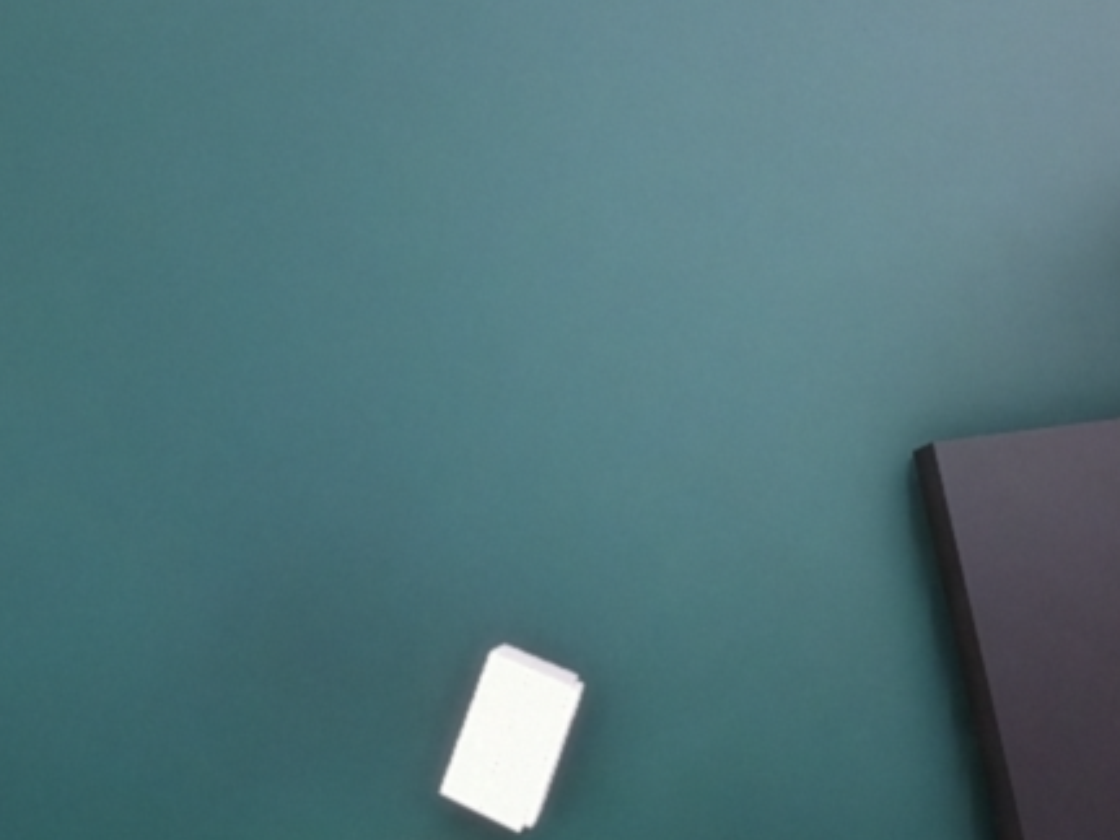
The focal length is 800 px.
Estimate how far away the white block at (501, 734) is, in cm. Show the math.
Physical size ≈ 2.1 cm
Edges: (464, 721), (559, 755)
Size in pixels = √((559 - 464)² + (755 - 721)²) = 101 px
Depth = focal length × physical size / size in pixels = 800 × 2.1 / 101 = 16.6 cm
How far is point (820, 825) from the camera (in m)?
0.170
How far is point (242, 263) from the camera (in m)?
0.226
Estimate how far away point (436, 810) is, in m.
0.186
